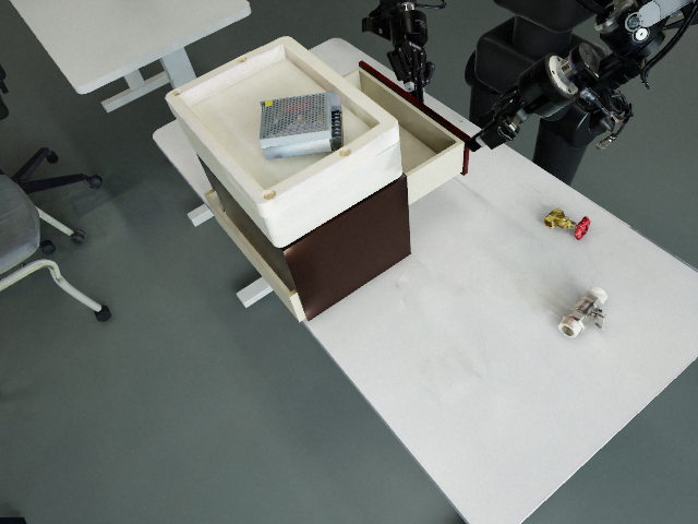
Q1. For my depth test, please say which of the brass valve located at (556, 217) and the cream box located at (301, 192) is the farther object.
A1. The brass valve

Q2. For my depth test, please say which of the chair located at (14, 236) and the silver metal valve located at (568, 328) is the farther object.
A2. The chair

Q3. For my depth test, please say which of the silver metal power supply located at (292, 130) and the point at (112, 248) is the farther object.
A3. The point at (112, 248)

Q4. For my depth test, please say which of the point at (332, 305) and the point at (653, 238) is the farther object.
A4. The point at (653, 238)

Q5. For my depth test, please say which of the point at (111, 404) and the point at (334, 117) is the farther object.
A5. The point at (111, 404)

Q6. For my depth test, please say which of the point at (522, 464) and the point at (144, 238) is the farther object.
A6. The point at (144, 238)

Q7. how far between the silver metal valve located at (568, 328) and the cream box located at (301, 192)
A7. 50.4 cm

